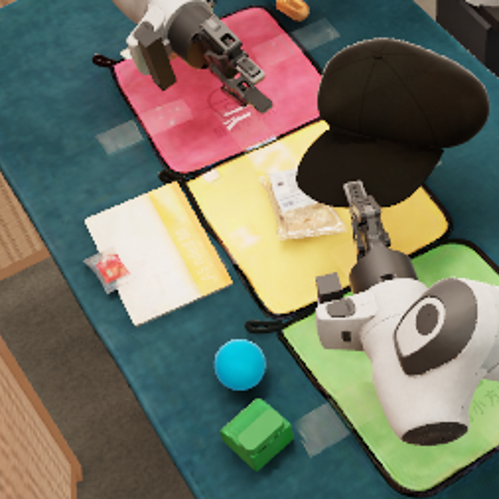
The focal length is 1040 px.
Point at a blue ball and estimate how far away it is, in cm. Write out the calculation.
Position in the image: (243, 357)
Endpoints: (215, 364), (266, 364)
Size in pixels = 266 - 215 = 51 px
True size ≈ 6.3 cm
Distance from the camera = focal length × true size / size in pixels = 1040 × 6.3 / 51 = 128.5 cm
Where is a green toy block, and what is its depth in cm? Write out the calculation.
Position in the image: (265, 436)
Endpoints: (238, 414), (278, 453)
Size in pixels = √((278 - 238)² + (453 - 414)²) = 56 px
True size ≈ 6.7 cm
Distance from the camera = focal length × true size / size in pixels = 1040 × 6.7 / 56 = 124.4 cm
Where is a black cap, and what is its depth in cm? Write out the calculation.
Position in the image: (379, 133)
Endpoints: (317, 111), (453, 145)
Size in pixels = √((453 - 317)² + (145 - 111)²) = 140 px
True size ≈ 17.2 cm
Distance from the camera = focal length × true size / size in pixels = 1040 × 17.2 / 140 = 127.8 cm
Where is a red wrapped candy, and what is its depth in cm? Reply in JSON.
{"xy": [115, 279], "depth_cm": 141.7}
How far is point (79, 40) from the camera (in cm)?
171.7
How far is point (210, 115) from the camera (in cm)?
158.4
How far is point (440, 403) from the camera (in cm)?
103.0
